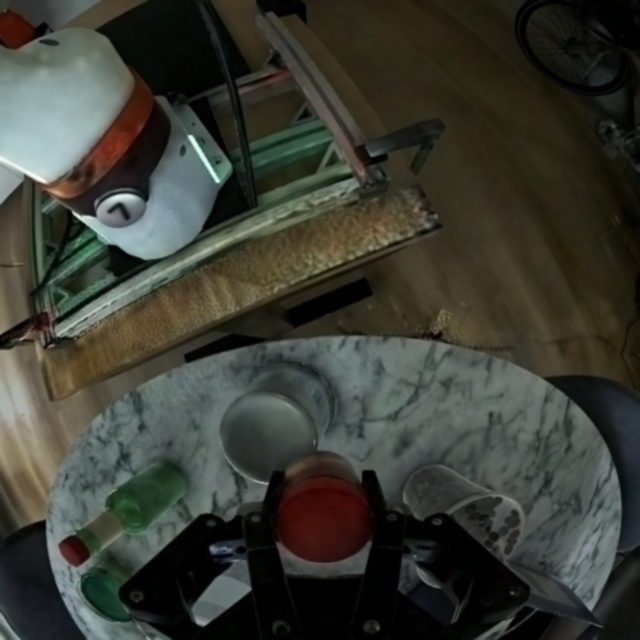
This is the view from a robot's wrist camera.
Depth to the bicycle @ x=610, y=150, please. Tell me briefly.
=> The camera is 966 mm from the bicycle @ x=610, y=150.
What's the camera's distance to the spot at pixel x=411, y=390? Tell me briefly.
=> It's roughly 310 mm from the lens.
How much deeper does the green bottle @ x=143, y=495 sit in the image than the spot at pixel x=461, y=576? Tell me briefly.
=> 137 mm, approximately.
